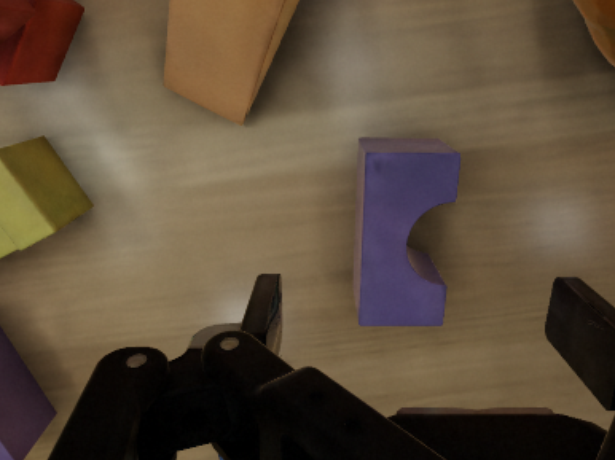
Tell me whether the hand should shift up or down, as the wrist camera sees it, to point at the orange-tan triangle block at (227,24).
up
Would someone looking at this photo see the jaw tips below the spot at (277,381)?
no
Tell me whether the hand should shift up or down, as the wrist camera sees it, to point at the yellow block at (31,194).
up
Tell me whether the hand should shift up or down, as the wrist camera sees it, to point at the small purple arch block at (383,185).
up
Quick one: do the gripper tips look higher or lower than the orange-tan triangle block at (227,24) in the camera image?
lower
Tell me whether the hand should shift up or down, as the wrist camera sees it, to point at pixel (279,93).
up
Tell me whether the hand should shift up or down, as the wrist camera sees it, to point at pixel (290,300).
down
